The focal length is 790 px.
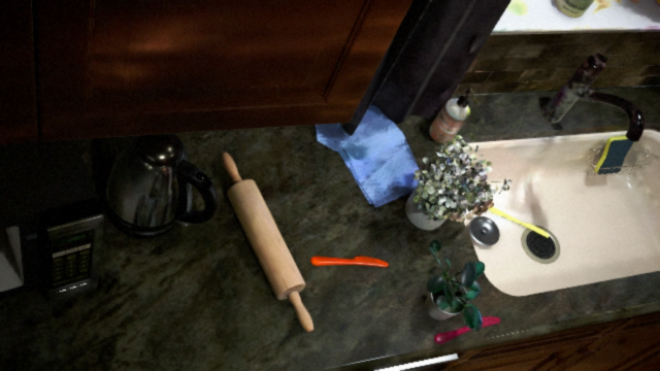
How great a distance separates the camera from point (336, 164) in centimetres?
179.8

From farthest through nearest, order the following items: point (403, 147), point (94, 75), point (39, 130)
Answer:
1. point (403, 147)
2. point (39, 130)
3. point (94, 75)

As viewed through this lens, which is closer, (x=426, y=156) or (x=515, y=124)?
(x=426, y=156)

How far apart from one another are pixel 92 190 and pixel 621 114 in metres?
1.49

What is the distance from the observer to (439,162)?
171.7 centimetres

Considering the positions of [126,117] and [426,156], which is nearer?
[126,117]

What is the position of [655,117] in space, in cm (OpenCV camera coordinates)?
(89.8, -18.6, 218.4)

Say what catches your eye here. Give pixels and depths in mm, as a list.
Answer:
- wooden rolling pin (276,270): 1554 mm
- pink plastic knife (441,337): 1637 mm
- large pale plant (433,188): 1607 mm
- green plant (441,305): 1595 mm
- hand soap bottle (461,111): 1827 mm
- sink strainer (479,232): 2081 mm

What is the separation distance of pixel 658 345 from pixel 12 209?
1.89 meters

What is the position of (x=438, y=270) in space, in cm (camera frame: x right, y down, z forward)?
(23.8, 18.6, 172.9)

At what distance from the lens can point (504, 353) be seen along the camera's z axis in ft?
6.12

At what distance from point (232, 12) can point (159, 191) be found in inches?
23.89

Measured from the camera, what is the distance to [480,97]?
6.677 ft

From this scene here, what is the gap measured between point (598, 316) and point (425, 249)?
1.404ft

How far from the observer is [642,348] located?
2.32 metres

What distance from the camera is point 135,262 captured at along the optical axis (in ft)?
5.06

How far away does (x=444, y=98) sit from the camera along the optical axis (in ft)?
6.15

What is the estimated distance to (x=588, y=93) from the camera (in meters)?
1.92
